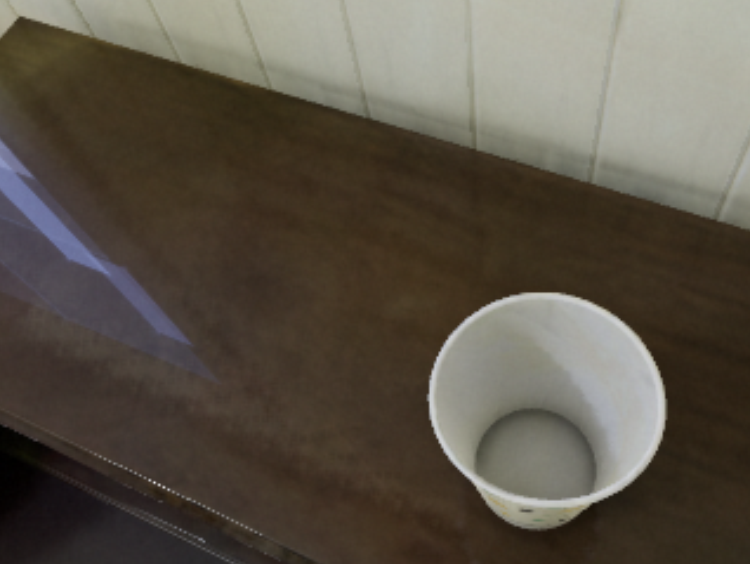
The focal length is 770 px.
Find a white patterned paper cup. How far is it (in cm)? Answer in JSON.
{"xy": [550, 404], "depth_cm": 39.5}
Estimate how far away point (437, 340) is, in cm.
43.4
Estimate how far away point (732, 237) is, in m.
0.447
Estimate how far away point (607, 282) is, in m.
0.441
